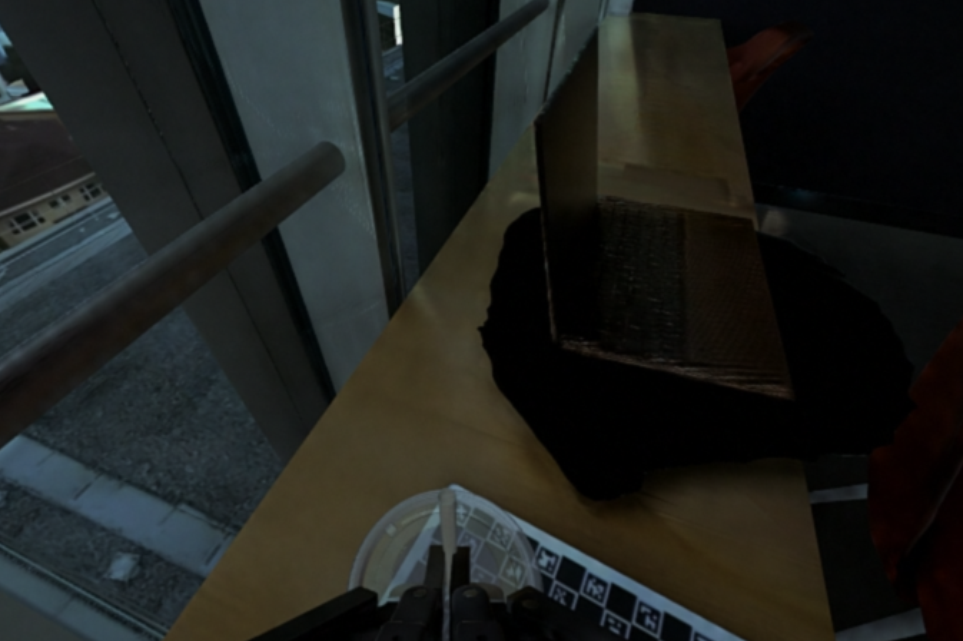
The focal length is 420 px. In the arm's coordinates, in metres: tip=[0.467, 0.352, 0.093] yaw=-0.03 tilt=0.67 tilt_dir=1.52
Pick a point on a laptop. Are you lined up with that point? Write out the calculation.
Laptop: at (673, 311)
Where the gripper would land if lowered straight down: (450, 595)
Gap right in the picture ≈ 0.243 m
Gap up in the picture ≈ 0.293 m
Picture right, in the arm's axes = (cos(yaw), sin(yaw)) = (cos(-0.03), sin(-0.03)) = (1.000, -0.030)
Picture up, in the arm's axes = (-sin(yaw), cos(yaw)) = (0.030, 1.000)
Move = gap right * picture right + gap up * picture up = 0.243 * (1.000, -0.030) + 0.293 * (0.030, 1.000) = (0.252, 0.286) m
Goal = tip + move = (0.467, 0.352) + (0.252, 0.286) = (0.719, 0.638) m
Length of the move = sqrt(0.252^2 + 0.286^2) = 0.381 m
Lined up (within 0.02 m)? 0.381 >= 0.02, so no
